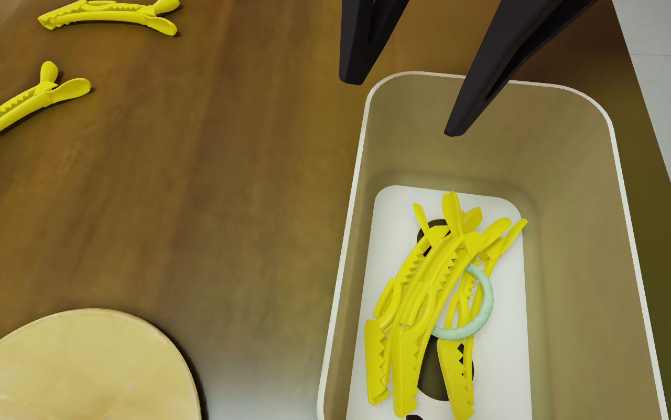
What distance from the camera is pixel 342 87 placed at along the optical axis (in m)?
0.319

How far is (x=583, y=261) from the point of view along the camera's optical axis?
194 millimetres

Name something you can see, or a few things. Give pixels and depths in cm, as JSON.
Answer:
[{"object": "pale green ring", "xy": [448, 333], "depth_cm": 20.9}, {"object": "yellow hair clip", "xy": [409, 365], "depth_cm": 20.2}]

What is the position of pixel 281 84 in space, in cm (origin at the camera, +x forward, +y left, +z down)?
(32.2, 4.0, -9.2)

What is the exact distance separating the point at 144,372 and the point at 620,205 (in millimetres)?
225

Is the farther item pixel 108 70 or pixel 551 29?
pixel 108 70

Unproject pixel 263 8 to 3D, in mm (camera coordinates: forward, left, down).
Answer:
(364, 59, -167)

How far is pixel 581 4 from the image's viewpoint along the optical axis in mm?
140

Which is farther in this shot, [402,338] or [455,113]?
[402,338]

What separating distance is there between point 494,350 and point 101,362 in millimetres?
199

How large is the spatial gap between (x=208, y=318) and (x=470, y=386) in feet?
0.455

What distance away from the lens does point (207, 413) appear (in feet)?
0.708

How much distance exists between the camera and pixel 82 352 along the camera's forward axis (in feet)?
0.729

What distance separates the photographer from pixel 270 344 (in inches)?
9.12

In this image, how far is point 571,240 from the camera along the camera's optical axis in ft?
0.685

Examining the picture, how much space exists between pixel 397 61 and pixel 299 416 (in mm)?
251

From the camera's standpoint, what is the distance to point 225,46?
1.124ft

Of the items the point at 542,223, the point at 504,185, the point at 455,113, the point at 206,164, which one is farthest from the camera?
the point at 206,164
